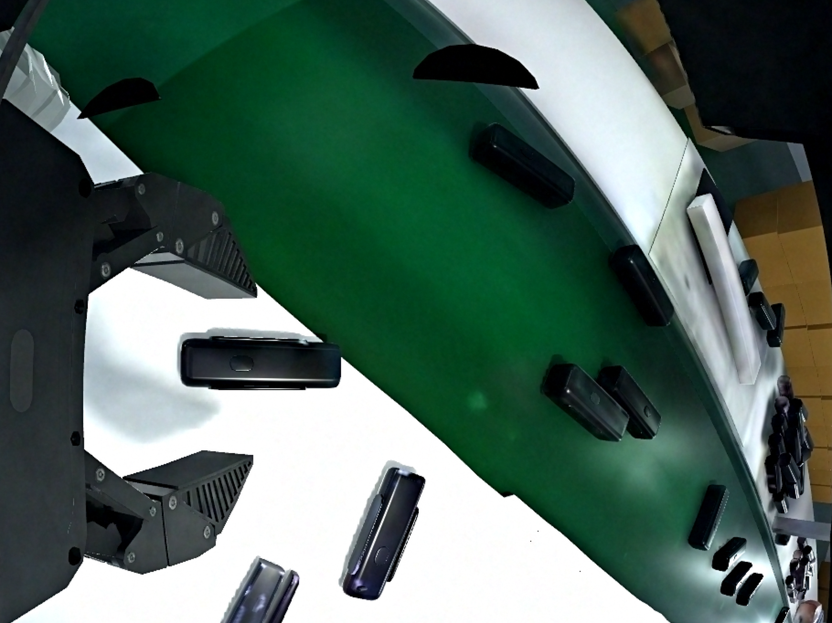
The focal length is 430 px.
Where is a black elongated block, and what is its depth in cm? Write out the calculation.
Position in the image: (284, 355)
Endpoints: (260, 390), (261, 337)
Size in the image = sqrt((261 - 260)^2 + (390 - 337)^2) = 53 px
Actual size: about 3.0 cm
Distance from the camera = focal length * actual size / size in the image = 430 * 3.0 / 53 = 24.3 cm
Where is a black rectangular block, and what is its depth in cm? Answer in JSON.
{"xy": [637, 264], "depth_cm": 39.0}
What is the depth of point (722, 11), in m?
0.013
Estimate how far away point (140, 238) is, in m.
0.099
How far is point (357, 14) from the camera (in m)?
0.296
